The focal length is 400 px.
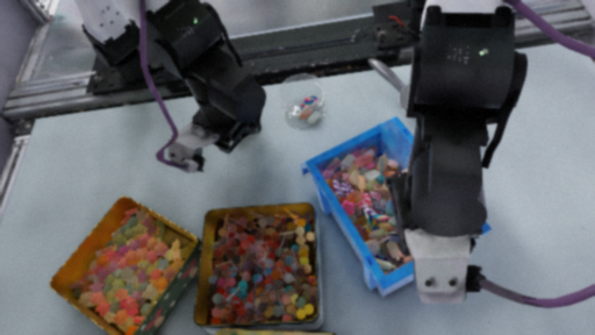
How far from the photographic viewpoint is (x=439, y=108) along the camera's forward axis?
13.50 inches

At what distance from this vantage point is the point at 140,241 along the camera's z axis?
63.7cm

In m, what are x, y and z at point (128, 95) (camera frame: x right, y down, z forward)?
(-0.359, -0.152, 0.840)

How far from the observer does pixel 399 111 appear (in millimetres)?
720

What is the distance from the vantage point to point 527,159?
2.082ft

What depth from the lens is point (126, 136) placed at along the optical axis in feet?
2.57

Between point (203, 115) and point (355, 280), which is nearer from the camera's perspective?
point (355, 280)

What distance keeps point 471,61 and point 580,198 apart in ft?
1.41

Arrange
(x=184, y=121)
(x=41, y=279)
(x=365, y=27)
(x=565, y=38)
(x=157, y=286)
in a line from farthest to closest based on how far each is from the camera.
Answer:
(x=365, y=27) → (x=184, y=121) → (x=41, y=279) → (x=157, y=286) → (x=565, y=38)

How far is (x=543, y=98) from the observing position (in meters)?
0.69

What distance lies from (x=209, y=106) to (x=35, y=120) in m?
0.50

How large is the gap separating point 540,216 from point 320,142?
362mm

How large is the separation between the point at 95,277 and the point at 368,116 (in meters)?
0.53

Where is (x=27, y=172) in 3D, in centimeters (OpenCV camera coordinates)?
(-52.6, 1.0, 77.2)

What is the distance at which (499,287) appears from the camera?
333mm

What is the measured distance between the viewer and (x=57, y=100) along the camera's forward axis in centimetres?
87.0

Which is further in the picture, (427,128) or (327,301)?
(327,301)

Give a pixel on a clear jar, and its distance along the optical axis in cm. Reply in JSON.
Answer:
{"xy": [313, 118], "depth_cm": 69.9}
